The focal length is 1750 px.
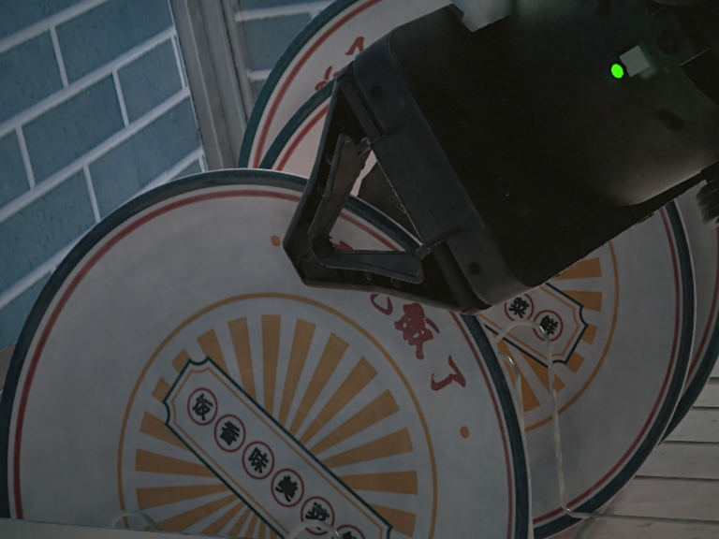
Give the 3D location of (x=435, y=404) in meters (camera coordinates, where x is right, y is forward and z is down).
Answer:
(0.021, 0.484, 0.037)

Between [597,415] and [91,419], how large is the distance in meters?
0.18

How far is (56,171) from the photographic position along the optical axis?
38.71 inches

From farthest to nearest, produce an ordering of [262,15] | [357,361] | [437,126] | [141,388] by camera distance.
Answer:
[262,15] → [141,388] → [357,361] → [437,126]

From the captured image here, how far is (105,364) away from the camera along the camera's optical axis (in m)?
0.54

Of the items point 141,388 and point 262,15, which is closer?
point 141,388

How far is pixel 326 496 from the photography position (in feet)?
1.65

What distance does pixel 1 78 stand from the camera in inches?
36.81

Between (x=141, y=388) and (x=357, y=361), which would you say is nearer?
(x=357, y=361)

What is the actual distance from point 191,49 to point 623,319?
1.982 feet

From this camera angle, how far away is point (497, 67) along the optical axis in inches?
15.62

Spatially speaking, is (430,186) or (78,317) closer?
(430,186)

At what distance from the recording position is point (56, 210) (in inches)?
38.58

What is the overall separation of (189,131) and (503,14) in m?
0.77

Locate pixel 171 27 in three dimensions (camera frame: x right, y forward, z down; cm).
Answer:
(-12.2, 113.8, -15.7)

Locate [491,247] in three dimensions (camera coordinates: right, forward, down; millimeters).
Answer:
(29, 382, -5)

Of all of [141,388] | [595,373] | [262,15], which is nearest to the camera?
[141,388]

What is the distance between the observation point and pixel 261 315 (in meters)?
0.51

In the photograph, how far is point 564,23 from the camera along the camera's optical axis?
38.0 centimetres

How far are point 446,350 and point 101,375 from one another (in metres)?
0.12

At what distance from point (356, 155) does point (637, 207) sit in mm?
73

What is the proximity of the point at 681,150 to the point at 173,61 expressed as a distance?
2.587ft

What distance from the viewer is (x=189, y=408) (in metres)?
0.53
